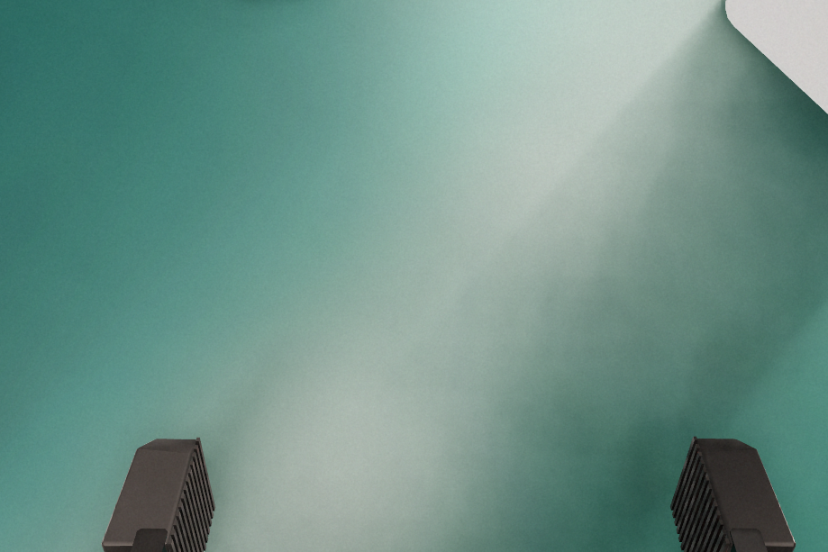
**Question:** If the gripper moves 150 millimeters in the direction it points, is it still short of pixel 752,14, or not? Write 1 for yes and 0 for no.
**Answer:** 0

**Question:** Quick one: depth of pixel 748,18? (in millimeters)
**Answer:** 159

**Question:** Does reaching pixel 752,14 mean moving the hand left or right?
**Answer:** right

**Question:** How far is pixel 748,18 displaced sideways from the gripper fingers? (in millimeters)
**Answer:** right: 57

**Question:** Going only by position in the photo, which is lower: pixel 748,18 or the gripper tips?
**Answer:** the gripper tips

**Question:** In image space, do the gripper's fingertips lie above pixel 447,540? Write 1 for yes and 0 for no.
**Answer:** 1

